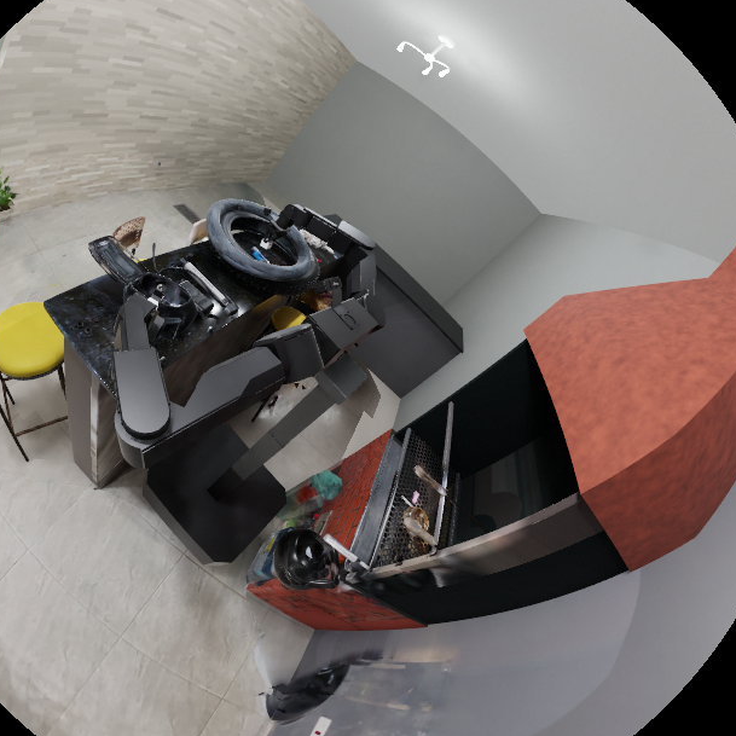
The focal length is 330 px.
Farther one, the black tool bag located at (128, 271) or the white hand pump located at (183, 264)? The white hand pump
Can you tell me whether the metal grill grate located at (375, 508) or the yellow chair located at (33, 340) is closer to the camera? The yellow chair
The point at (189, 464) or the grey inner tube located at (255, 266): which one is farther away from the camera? The point at (189, 464)
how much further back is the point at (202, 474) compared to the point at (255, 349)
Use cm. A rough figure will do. 79 cm
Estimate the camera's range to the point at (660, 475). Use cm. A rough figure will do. 46 cm
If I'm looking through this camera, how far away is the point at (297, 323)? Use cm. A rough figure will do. 184 cm
